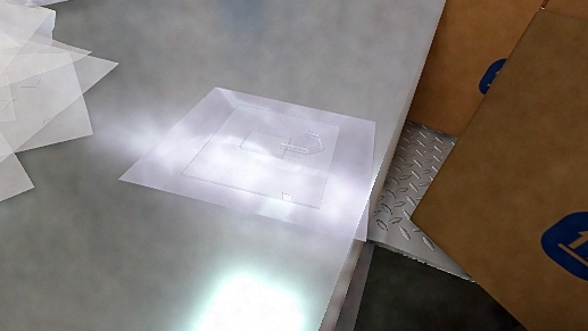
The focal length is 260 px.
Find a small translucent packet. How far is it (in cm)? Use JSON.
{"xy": [309, 151], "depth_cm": 7.9}
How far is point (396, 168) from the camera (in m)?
0.566
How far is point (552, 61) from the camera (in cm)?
24.1
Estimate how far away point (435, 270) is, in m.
0.924
